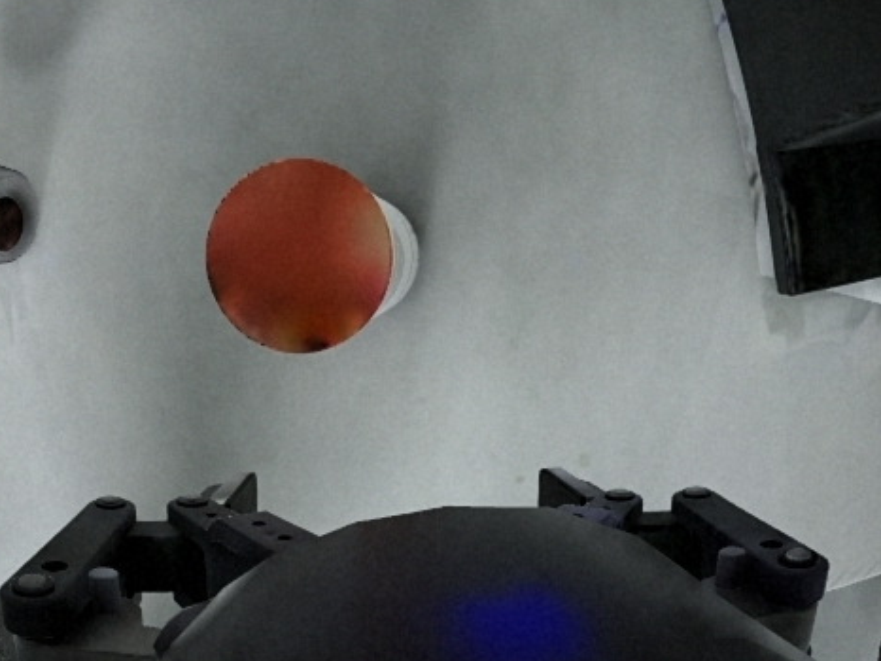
Q: Would the container lid @ 267,255 make it through a 20 cm-wide passage? (Y/N)
A: Y
